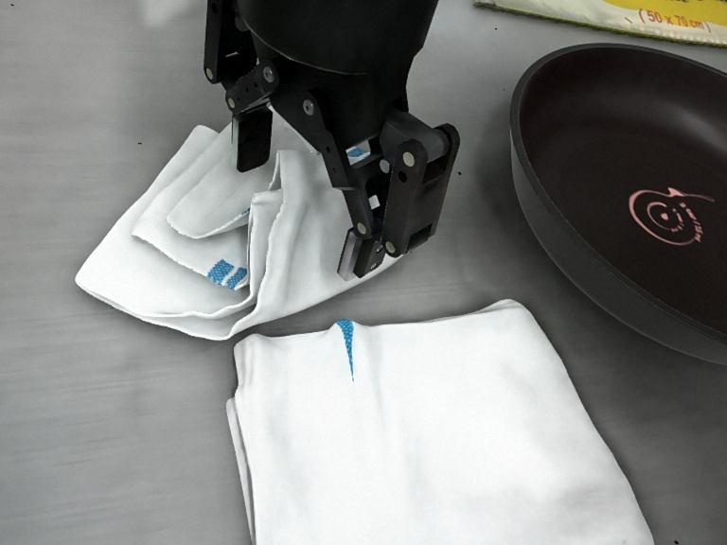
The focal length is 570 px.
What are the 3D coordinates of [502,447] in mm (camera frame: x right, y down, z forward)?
(70, 89, 289)

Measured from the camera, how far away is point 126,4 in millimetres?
485

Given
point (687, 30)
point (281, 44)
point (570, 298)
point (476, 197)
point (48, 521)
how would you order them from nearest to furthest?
1. point (281, 44)
2. point (48, 521)
3. point (570, 298)
4. point (476, 197)
5. point (687, 30)

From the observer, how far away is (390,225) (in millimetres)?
239

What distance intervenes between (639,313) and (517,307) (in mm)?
78

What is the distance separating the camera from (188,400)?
298 millimetres

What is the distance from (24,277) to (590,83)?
46.8 centimetres

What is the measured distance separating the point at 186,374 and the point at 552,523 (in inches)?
7.86

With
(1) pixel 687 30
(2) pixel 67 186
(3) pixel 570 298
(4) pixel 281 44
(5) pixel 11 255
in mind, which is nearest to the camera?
(4) pixel 281 44

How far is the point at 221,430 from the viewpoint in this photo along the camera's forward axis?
29.2cm

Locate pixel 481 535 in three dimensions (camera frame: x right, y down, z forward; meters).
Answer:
(0.054, 0.121, 0.262)

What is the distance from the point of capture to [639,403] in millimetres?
354

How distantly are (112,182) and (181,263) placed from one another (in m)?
0.097

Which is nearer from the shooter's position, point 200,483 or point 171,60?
point 200,483

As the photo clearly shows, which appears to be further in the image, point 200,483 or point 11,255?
point 11,255

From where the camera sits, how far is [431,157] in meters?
0.215

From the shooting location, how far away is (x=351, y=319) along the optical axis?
347 millimetres

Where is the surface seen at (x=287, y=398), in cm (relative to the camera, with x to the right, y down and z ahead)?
(-3.9, 6.5, 29.1)

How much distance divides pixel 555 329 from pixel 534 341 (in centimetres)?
5.9

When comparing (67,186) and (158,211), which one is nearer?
(158,211)

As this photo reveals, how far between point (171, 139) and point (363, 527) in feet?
0.950

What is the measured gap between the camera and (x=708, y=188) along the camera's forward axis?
0.489m

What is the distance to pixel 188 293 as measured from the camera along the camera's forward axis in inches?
12.59
